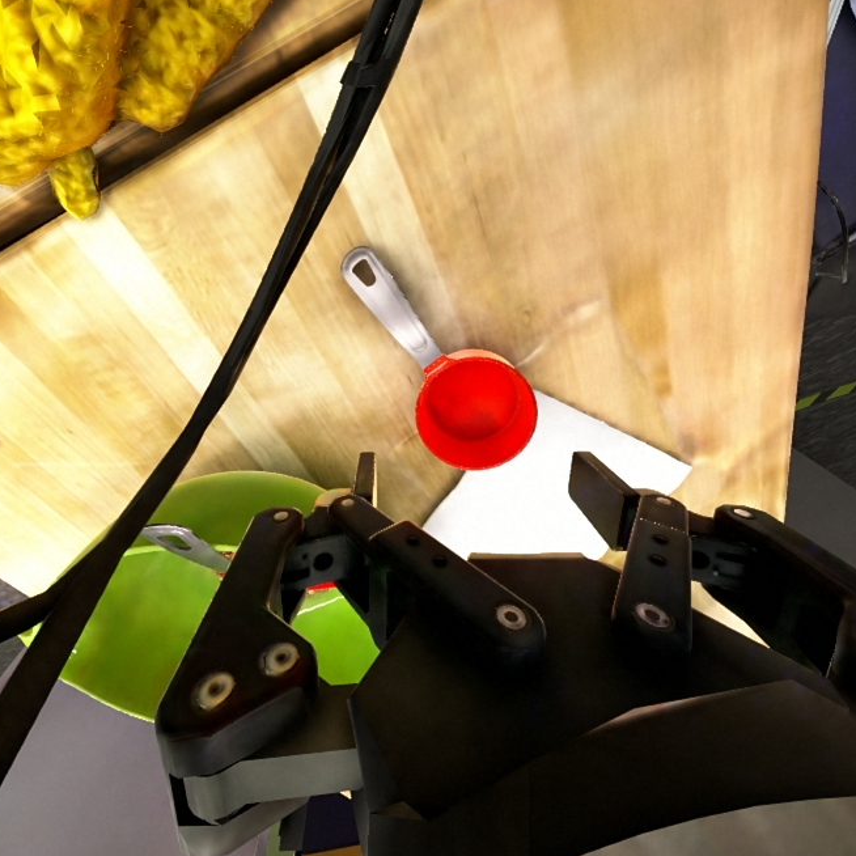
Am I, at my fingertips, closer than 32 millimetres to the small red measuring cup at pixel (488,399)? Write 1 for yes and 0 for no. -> 0
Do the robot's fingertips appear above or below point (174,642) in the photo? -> above
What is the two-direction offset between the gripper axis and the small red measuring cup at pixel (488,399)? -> right by 21 millimetres, then up by 15 millimetres
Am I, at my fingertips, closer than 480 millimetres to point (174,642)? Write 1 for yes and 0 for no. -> 1
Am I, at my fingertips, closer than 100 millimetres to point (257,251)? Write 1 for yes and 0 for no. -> 0
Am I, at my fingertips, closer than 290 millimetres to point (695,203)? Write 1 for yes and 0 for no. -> 1
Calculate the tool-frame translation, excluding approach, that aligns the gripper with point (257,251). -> left by 103 millimetres, then up by 96 millimetres
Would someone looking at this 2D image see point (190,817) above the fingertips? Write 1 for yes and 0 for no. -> 0
